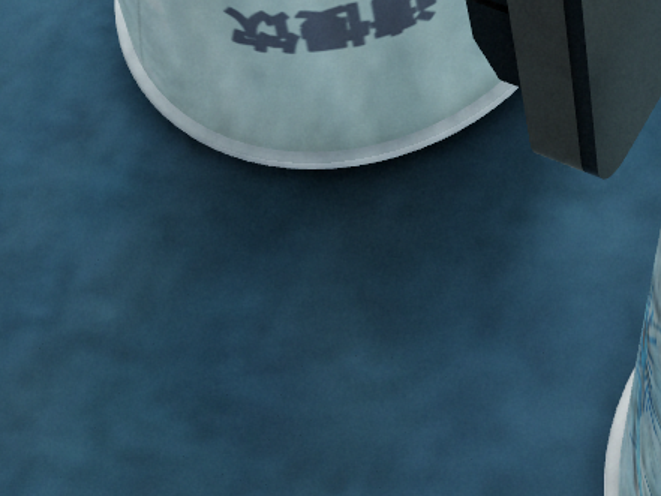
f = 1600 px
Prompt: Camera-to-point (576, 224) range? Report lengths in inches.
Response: 8.6 inches

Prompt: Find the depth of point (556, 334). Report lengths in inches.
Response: 8.3 inches

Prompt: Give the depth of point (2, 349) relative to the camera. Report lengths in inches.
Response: 8.9 inches

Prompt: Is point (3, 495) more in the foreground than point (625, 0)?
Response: nope

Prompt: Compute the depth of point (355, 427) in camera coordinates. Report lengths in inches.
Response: 8.2 inches

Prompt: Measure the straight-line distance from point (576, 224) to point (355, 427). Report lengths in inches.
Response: 1.6 inches

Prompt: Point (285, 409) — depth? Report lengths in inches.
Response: 8.4 inches

